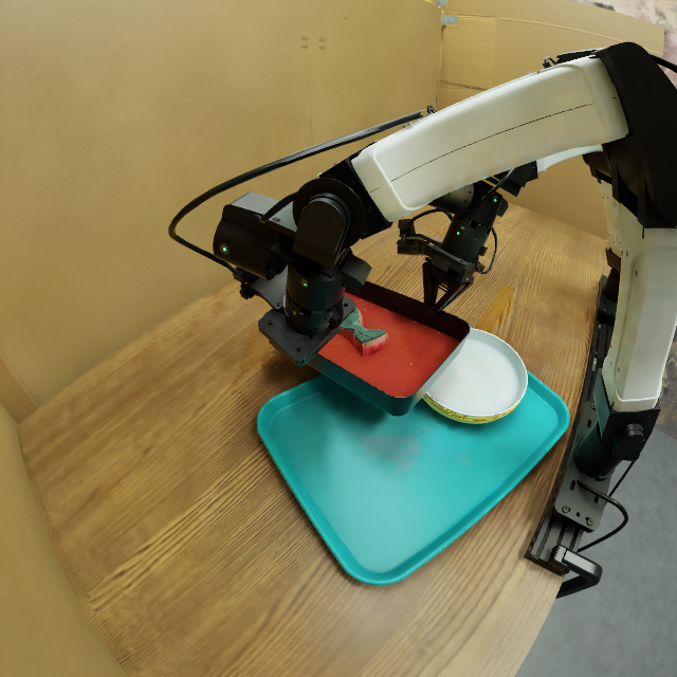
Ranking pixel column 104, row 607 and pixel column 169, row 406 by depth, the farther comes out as pixel column 169, row 406.
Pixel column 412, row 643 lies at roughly 26 centimetres from the camera.
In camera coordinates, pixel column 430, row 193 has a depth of 21 centimetres.
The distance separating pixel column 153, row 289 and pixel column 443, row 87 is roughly 126 centimetres.
